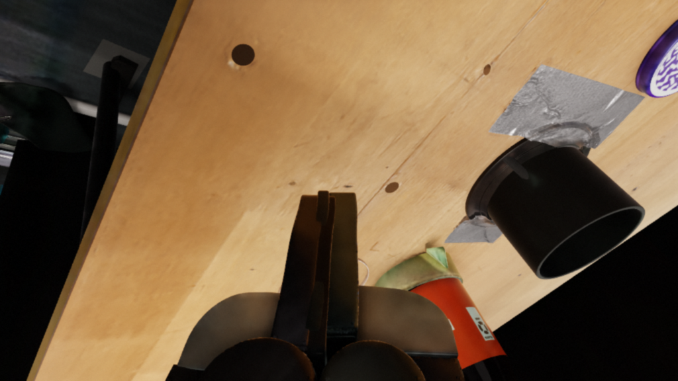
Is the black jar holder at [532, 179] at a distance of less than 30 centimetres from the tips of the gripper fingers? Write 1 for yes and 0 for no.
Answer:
1
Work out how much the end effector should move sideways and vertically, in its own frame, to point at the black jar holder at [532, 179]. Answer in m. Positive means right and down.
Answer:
(0.134, 0.074)
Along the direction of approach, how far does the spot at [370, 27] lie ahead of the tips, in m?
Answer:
0.109
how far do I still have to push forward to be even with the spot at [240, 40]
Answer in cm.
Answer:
9.1
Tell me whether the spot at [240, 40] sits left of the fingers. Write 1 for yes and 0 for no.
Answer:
1
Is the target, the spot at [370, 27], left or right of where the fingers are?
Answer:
right
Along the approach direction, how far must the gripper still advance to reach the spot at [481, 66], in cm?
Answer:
13.9
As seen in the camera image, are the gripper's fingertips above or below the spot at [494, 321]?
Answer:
above
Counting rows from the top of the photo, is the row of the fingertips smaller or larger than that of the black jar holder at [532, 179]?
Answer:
larger
